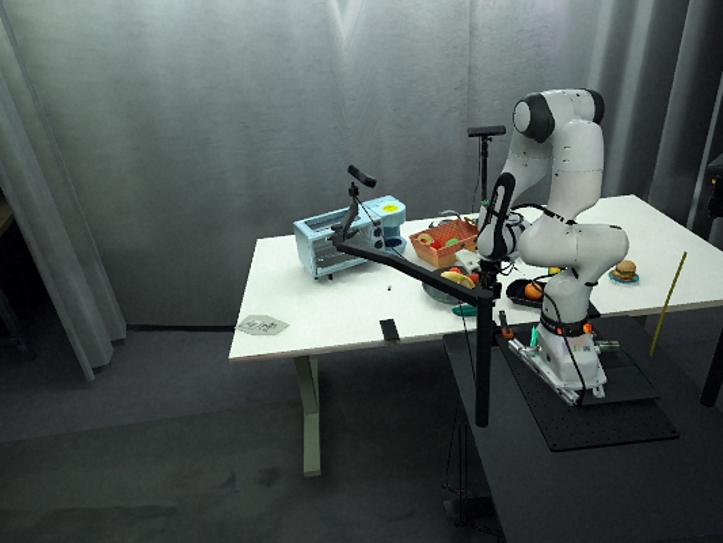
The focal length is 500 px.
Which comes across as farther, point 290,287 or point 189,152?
point 189,152

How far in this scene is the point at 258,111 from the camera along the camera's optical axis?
2.538 meters

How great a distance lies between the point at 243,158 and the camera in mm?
2649

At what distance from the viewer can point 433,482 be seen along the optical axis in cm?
205.4

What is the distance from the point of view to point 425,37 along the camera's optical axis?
8.140 feet

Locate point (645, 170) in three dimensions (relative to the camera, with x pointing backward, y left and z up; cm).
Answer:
(-299.3, -167.0, 59.6)

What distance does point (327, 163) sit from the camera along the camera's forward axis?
8.939 feet

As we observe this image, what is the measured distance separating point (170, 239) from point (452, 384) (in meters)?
1.745

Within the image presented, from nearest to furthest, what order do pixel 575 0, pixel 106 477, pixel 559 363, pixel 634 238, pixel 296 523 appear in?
pixel 559 363, pixel 296 523, pixel 634 238, pixel 106 477, pixel 575 0

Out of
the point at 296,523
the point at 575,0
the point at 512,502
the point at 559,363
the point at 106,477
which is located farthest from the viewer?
the point at 575,0

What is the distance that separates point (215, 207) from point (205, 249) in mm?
273

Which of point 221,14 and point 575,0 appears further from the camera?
point 575,0

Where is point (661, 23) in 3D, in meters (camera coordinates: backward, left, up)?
(-2.580, -1.522, 1.258)

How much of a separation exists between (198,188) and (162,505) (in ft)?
5.032

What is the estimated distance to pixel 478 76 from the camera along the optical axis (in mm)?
2582

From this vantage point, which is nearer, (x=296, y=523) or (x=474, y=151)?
(x=296, y=523)

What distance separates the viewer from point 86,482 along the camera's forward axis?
7.283ft

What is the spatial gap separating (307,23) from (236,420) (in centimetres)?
193.4

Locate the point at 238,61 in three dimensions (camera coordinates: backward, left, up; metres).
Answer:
(-2.423, 0.595, 1.008)

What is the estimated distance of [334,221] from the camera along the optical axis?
2128 millimetres

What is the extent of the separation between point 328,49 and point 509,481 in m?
2.098

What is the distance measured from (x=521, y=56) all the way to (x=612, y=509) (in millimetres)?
2204

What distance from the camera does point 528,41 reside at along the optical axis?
2.529 meters
